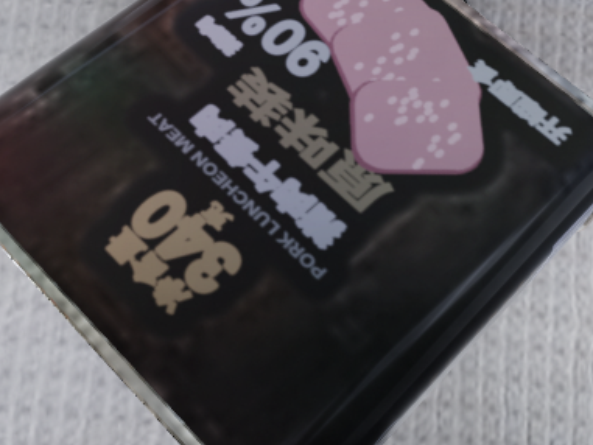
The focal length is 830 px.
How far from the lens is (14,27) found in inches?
12.36

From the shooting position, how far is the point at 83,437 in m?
0.28

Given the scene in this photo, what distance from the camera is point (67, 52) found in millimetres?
154

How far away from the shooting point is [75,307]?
0.428 ft

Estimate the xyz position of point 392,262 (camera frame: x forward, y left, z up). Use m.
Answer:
(0.135, -0.016, -0.006)

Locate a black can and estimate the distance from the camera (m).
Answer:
[287,287], 0.133 m

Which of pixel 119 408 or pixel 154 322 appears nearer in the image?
pixel 154 322

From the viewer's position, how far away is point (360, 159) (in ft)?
0.47

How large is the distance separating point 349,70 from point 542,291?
17.6 cm

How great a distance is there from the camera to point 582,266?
0.30m

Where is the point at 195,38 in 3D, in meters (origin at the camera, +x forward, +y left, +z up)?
(0.153, 0.019, 0.034)

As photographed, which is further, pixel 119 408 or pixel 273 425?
pixel 119 408

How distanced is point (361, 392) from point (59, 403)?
0.19 m

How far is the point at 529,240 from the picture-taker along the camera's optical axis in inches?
5.54

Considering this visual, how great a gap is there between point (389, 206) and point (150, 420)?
0.18 m

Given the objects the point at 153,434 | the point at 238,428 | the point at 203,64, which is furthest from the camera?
the point at 153,434

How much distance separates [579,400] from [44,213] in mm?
218

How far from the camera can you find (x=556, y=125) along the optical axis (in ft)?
0.48
